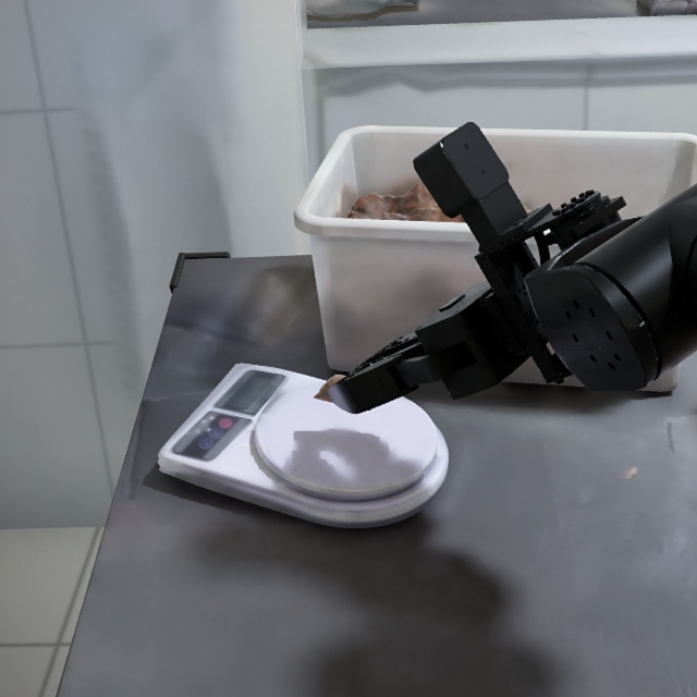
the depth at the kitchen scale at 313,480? 0.957m
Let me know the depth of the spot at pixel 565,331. 0.715m
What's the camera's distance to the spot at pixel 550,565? 0.911m
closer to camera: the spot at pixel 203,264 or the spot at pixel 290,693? the spot at pixel 290,693
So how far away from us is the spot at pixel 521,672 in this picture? 0.822m
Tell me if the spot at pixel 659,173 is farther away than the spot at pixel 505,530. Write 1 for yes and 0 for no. 1
